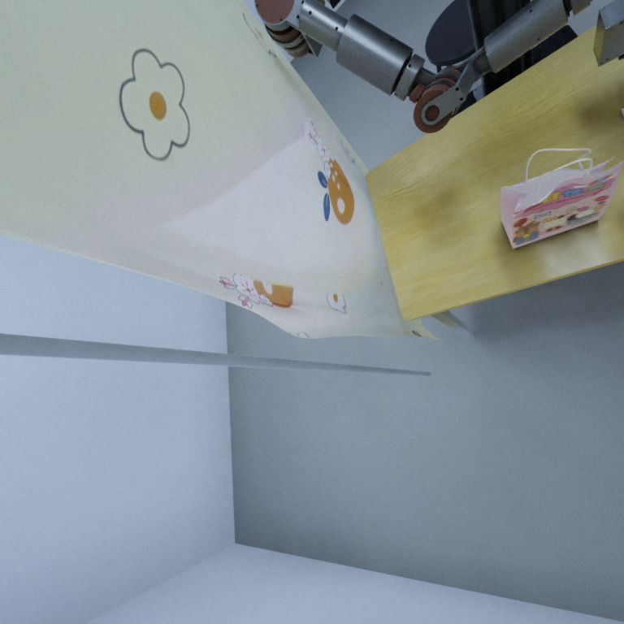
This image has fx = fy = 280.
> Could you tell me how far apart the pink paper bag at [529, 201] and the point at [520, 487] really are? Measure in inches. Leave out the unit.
44.8
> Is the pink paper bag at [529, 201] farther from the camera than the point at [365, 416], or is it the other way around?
point at [365, 416]
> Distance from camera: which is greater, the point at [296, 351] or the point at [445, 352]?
point at [296, 351]
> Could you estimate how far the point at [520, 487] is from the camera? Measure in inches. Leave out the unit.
43.9
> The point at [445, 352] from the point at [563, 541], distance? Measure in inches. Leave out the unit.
30.8
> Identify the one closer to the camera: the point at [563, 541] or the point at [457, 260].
point at [457, 260]
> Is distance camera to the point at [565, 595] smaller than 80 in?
Yes
